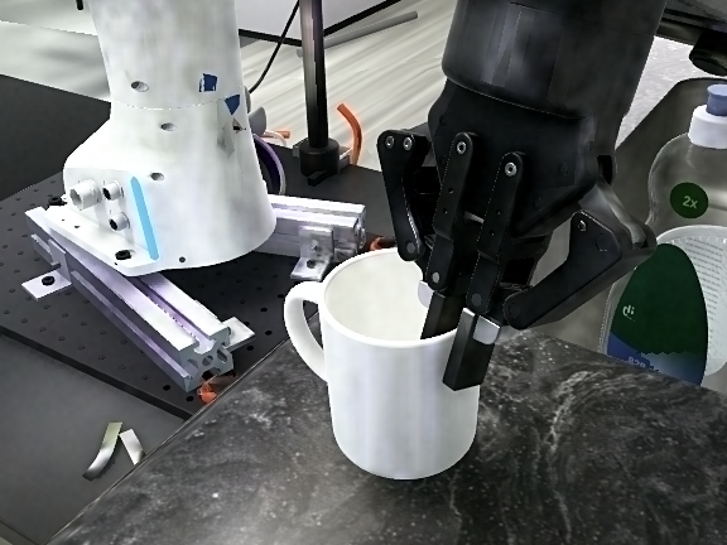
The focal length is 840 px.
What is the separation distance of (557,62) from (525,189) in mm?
52

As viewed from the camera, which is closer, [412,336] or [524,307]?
[524,307]

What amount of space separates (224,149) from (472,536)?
1.311 ft

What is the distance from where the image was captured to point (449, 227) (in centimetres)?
34.3

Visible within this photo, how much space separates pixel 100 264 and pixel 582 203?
539 mm

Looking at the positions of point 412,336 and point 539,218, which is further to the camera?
point 412,336

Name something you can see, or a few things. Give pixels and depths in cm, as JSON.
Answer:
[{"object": "curved strip", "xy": [100, 459], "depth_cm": 61.8}, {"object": "white mug", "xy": [396, 410], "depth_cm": 37.4}]

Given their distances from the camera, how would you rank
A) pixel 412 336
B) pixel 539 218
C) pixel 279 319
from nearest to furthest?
1. pixel 539 218
2. pixel 412 336
3. pixel 279 319

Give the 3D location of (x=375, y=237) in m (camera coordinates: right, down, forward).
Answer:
(0.012, -0.036, 0.861)

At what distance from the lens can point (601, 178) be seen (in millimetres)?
314

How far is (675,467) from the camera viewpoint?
0.44 metres

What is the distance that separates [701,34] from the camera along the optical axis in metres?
0.35

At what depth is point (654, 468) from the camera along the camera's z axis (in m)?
0.44

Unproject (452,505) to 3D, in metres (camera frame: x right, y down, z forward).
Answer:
(0.045, 0.118, 0.424)

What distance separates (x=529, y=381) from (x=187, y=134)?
33.9cm

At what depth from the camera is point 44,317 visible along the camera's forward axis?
29.71 inches

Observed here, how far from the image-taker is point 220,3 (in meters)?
0.64

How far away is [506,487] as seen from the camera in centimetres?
43.3
